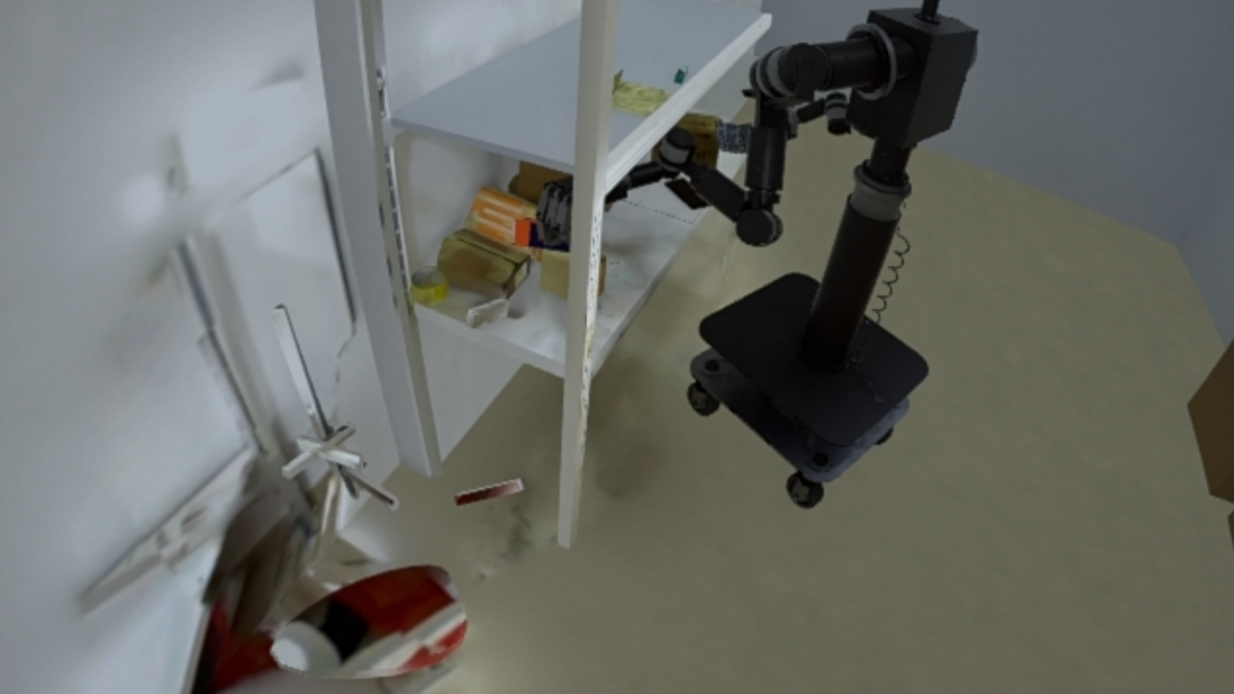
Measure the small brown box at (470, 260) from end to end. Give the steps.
Real size ≈ 22.0 cm
Edge pixels: (439, 248), (522, 281)
Size in the image = √((522 - 439)² + (281 - 248)²) = 89 px
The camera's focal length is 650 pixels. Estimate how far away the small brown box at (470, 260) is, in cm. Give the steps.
Depth = focal length × real size / size in the image = 650 × 22.0 / 89 = 160.7 cm
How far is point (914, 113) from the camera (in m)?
1.29
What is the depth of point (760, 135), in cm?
125.6
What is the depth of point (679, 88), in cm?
143.6
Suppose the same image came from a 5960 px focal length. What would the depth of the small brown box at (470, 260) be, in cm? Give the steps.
Depth = focal length × real size / size in the image = 5960 × 22.0 / 89 = 1473.3 cm
